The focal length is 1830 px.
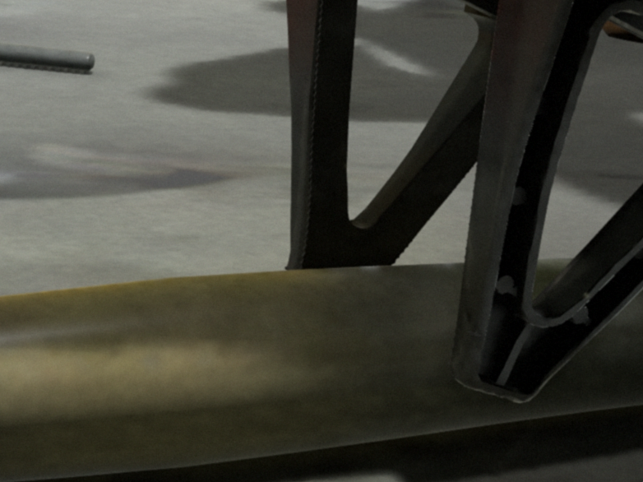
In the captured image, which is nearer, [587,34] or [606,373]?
[587,34]

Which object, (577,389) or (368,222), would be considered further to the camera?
(368,222)

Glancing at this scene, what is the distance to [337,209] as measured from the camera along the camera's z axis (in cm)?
32.1

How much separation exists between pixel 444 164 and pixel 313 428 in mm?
67

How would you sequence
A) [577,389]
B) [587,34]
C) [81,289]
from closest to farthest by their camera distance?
[587,34], [81,289], [577,389]

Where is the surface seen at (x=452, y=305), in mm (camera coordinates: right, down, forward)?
(21, 10, 294)

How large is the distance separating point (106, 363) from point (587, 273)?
7.4cm

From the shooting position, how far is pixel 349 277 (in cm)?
29.2

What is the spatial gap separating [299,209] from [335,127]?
0.016m

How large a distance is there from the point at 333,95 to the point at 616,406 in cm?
7.3

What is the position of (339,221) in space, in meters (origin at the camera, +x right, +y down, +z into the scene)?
(0.003, -0.003, 0.322)

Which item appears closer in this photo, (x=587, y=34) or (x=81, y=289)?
(x=587, y=34)

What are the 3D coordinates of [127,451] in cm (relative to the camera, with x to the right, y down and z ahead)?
(-2.9, 3.1, 27.1)

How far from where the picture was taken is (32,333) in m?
0.264

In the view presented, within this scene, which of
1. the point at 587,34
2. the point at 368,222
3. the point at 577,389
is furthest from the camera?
the point at 368,222

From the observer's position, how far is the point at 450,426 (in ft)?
0.986

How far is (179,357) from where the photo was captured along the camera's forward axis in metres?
0.270

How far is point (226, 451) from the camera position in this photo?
280 millimetres

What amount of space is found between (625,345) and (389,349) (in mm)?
46

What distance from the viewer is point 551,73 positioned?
261 millimetres

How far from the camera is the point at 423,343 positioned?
289 mm

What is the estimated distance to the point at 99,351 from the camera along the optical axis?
26.6 cm
